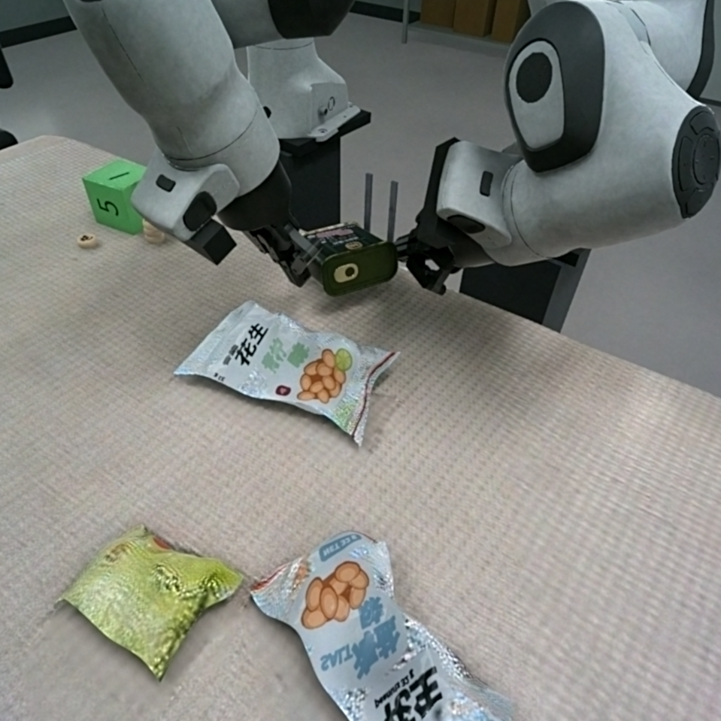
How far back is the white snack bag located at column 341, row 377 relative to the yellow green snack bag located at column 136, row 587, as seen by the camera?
15.2 cm
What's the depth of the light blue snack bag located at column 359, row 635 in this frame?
35.8 cm
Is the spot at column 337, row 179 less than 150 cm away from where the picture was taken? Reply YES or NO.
YES
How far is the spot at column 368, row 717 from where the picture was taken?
33.4 cm
